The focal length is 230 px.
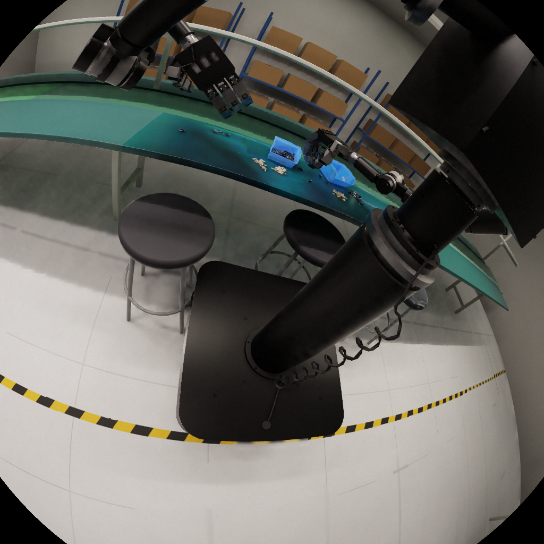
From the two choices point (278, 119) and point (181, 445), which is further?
point (278, 119)

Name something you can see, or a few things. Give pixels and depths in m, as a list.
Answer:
- blue bin (345, 177): 1.005 m

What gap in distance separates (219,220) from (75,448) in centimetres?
159.6

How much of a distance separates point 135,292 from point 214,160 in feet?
2.56

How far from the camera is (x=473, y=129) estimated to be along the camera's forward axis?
0.12 meters

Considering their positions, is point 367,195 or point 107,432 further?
point 367,195

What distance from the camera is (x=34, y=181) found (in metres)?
1.03

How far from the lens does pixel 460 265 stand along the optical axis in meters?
1.34

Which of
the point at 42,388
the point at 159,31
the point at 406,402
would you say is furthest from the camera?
the point at 406,402

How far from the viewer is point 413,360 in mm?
1631

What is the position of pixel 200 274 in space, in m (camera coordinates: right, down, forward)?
(-0.259, 0.009, 0.818)

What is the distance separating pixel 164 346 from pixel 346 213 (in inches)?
38.29

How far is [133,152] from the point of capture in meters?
0.57

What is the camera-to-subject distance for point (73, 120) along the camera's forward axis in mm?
523

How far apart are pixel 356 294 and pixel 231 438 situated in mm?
524

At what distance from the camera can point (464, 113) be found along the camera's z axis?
5.17 inches

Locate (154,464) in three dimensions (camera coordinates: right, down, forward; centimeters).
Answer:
(-47.7, 78.1, 63.9)

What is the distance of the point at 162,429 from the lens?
2.459 feet
